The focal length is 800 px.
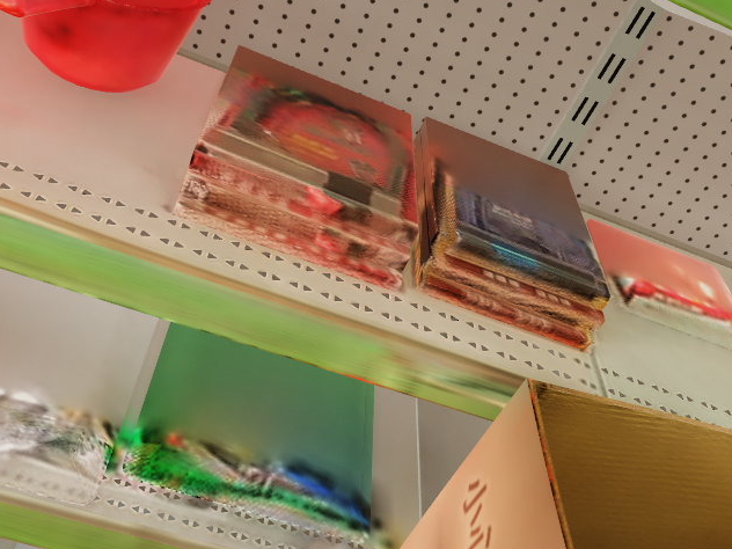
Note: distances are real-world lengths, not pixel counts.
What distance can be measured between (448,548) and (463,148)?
0.40 m

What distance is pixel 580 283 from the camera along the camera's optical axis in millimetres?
680

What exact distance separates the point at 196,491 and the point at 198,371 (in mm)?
151

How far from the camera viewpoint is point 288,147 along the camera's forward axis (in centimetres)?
66.2

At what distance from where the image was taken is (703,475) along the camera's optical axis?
24.25 inches

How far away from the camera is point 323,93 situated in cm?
77.1

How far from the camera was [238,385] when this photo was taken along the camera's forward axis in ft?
2.96

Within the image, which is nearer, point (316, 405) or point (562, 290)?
point (562, 290)

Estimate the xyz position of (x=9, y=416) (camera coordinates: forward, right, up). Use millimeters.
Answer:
(756, -341, -136)

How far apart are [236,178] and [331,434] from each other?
39.0 cm

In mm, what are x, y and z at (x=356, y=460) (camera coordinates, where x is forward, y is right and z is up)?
(892, -11, -209)

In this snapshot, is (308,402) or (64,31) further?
(308,402)

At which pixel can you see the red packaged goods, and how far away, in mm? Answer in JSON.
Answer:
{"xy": [667, 280], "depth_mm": 823}

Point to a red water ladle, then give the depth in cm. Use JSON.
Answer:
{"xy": [104, 31], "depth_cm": 63.6}

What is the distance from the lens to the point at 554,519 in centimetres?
46.5

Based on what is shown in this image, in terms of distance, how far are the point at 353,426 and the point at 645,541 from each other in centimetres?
36.3

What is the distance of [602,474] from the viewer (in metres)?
0.61

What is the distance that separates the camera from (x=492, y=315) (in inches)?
26.15
